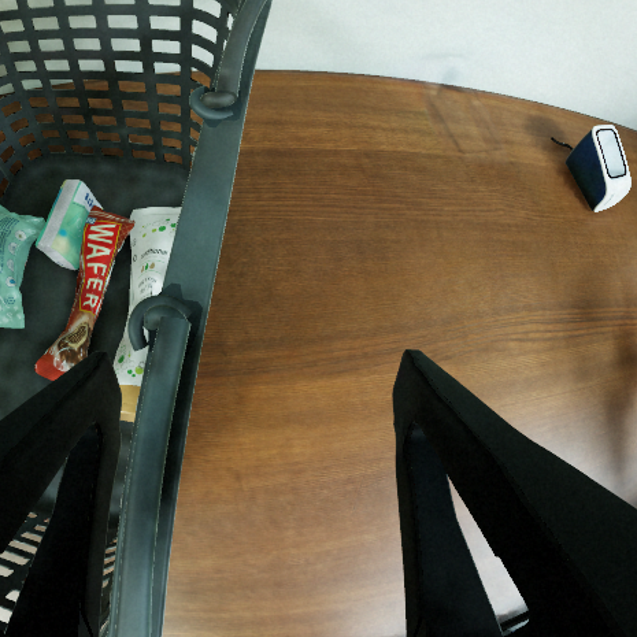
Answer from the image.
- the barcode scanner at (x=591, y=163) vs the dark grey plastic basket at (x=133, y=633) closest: dark grey plastic basket
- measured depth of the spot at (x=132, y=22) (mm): 393
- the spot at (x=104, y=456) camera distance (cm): 7.5
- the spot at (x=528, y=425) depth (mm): 449
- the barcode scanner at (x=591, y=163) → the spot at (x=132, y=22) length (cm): 67.6
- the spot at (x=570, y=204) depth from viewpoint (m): 0.570
